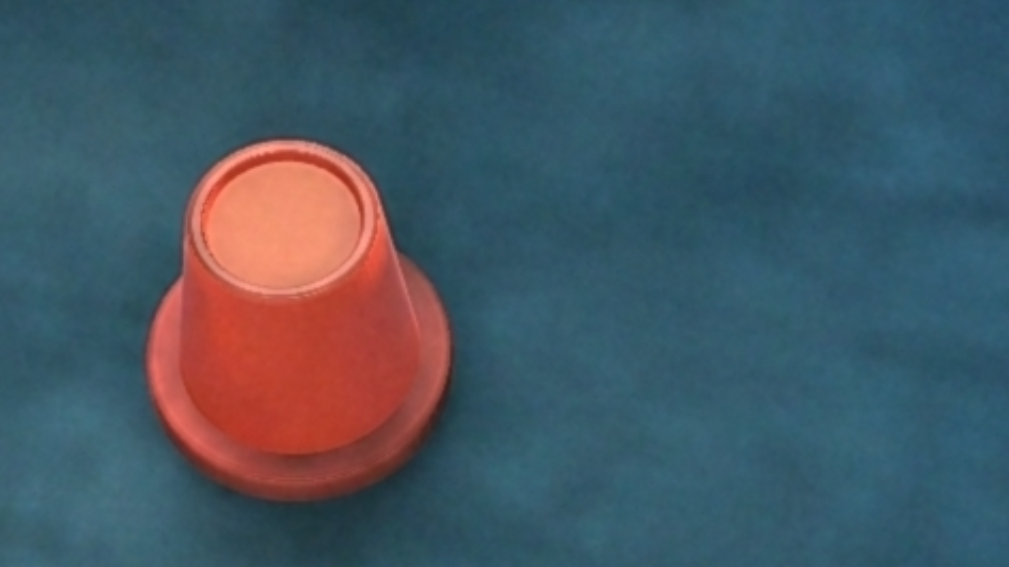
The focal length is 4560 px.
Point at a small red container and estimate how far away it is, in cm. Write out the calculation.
Pixel: (297, 261)
Endpoints: (260, 496), (360, 168)
Apparent size = sqrt((360 - 260)^2 + (496 - 168)^2) = 343 px
Real size ≈ 3.8 cm
Depth = focal length * real size / apparent size = 4560 * 3.8 / 343 = 50.5 cm
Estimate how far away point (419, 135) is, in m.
0.511
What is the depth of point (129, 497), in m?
0.490
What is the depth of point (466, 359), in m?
0.496
